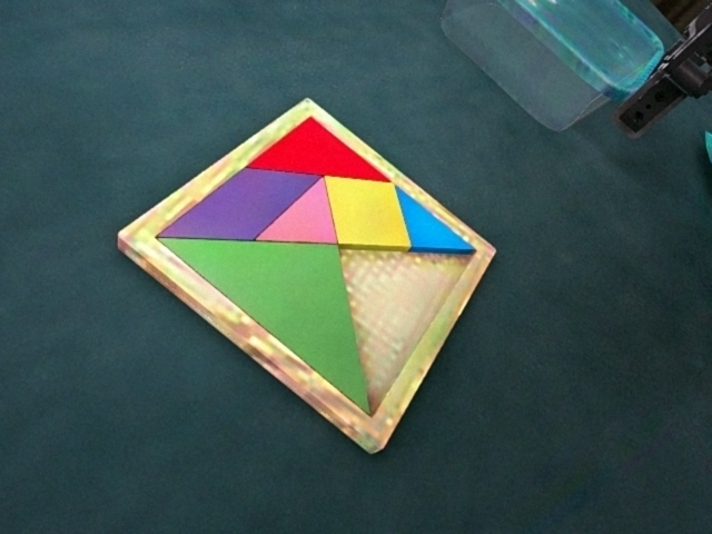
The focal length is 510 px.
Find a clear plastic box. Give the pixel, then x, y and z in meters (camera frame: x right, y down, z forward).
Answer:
(508,51), at (0.096, -0.135, 0.319)

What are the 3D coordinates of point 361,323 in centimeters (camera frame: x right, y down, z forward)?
(0.2, 2.2, 20.2)

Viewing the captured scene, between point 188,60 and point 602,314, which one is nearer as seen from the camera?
point 188,60

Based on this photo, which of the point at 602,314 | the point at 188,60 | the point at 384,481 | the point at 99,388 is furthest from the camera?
the point at 602,314

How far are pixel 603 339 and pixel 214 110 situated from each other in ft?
0.722

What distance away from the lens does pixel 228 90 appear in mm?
242

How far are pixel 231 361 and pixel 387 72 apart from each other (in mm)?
202

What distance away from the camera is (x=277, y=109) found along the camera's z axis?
0.816 feet

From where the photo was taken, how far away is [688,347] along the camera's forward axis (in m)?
0.282

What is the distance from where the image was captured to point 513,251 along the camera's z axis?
0.869 ft

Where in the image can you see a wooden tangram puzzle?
(414, 293)

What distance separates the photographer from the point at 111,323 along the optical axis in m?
0.168

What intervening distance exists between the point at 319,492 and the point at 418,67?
9.98 inches

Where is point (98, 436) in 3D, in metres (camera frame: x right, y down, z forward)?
(-0.076, 0.050, 0.150)

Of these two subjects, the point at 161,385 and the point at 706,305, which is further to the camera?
the point at 706,305

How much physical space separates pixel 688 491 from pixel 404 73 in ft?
0.854

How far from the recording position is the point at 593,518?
0.203 meters

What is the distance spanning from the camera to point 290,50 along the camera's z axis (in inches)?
10.85

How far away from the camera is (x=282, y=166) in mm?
220
